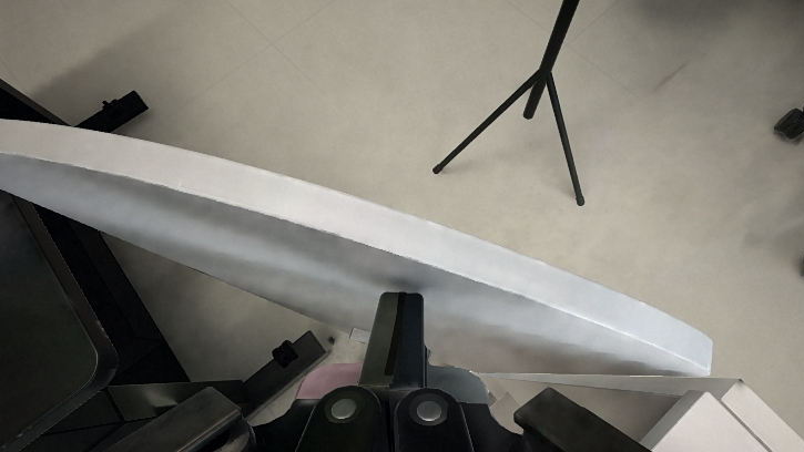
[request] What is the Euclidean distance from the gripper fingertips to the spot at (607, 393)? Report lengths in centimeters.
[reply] 13.0 centimeters
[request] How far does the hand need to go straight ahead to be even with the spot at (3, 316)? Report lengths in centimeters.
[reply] 12.0 centimeters
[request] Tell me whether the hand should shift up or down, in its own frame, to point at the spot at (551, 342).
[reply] down
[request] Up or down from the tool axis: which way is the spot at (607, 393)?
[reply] down
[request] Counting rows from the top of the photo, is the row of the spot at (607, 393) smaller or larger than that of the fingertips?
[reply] larger
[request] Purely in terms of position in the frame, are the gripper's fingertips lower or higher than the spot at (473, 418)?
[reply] higher
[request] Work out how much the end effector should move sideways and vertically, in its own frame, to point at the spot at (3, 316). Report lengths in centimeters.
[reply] left by 25.8 centimeters and down by 8.1 centimeters
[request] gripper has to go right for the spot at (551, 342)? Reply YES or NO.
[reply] YES
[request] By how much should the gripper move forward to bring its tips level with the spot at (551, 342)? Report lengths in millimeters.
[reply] 13 millimeters
